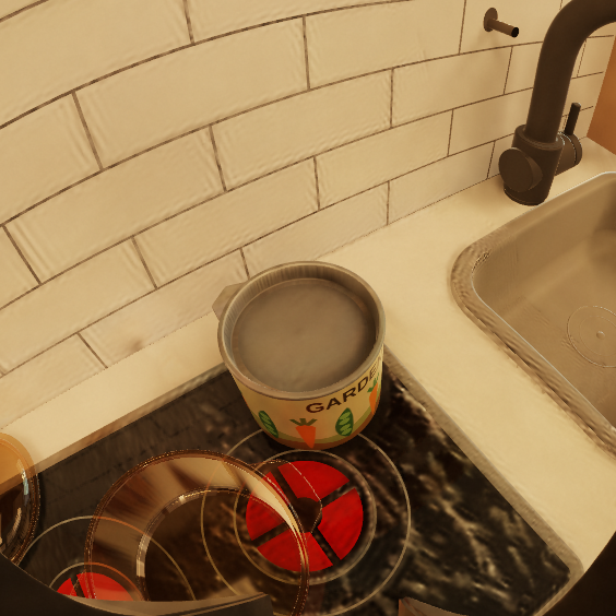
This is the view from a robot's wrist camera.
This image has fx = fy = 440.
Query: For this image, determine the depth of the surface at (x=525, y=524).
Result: 159 mm
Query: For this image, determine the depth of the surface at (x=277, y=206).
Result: 230 mm
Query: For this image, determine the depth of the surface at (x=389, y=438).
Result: 194 mm
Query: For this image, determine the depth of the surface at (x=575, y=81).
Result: 282 mm
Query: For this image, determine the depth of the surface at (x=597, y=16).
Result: 169 mm
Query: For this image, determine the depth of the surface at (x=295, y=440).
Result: 187 mm
